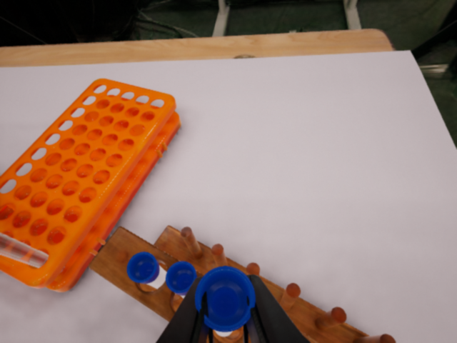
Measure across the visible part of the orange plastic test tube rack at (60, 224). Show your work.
Physical span ≈ 23.8 cm
Edges: (9, 275), (134, 85)
Apparent span = √((134 - 9)² + (275 - 85)²) = 227 px
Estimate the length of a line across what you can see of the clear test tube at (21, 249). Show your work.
Physical span ≈ 1.3 cm
Edges: (17, 260), (24, 244)
Apparent span = √((24 - 17)² + (260 - 244)²) = 17 px
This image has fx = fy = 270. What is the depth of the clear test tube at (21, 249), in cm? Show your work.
Depth = focal length · physical span / apparent span = 270 · 1.3 / 17 = 20.6 cm
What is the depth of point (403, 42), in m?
1.381
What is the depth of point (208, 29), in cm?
159.1
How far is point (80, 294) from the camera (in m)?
0.261
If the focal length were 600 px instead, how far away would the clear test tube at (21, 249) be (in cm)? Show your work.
Depth = focal length · physical span / apparent span = 600 · 1.3 / 17 = 45.9 cm
